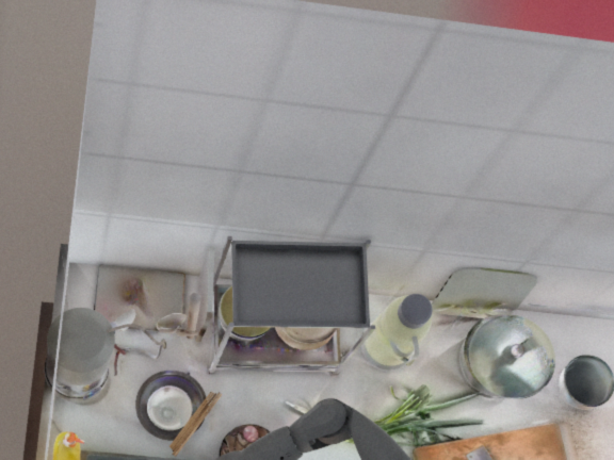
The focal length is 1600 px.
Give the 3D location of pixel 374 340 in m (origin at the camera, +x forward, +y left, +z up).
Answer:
(4.786, -0.203, -0.330)

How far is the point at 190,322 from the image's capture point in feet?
15.633

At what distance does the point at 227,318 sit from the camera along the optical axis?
15.378ft

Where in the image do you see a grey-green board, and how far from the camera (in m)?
(493, 283), 4.754 m

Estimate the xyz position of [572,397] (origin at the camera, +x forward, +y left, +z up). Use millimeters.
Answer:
(4888, -814, -514)

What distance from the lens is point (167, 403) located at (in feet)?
15.528

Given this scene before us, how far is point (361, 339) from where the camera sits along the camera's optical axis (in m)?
4.493

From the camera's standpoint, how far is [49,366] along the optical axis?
14.838 feet

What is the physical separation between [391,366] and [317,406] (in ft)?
1.525

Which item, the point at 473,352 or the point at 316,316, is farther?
the point at 473,352

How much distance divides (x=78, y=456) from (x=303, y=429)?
0.632m

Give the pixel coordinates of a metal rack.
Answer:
[337, 272]

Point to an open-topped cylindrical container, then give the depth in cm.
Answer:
(584, 376), 500.6 cm

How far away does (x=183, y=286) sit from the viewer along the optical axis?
4.861 m

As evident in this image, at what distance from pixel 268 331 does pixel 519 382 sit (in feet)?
2.549

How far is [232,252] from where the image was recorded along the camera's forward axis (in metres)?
4.402

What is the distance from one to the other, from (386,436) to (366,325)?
0.310m

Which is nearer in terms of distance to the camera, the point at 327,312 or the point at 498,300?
the point at 327,312

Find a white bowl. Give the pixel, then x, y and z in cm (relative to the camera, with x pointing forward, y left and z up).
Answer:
(175,413), at (473.1, 38.9, -54.4)

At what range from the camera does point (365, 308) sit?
4422mm

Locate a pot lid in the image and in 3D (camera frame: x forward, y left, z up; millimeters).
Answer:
[526,354], at (4864, -667, -378)
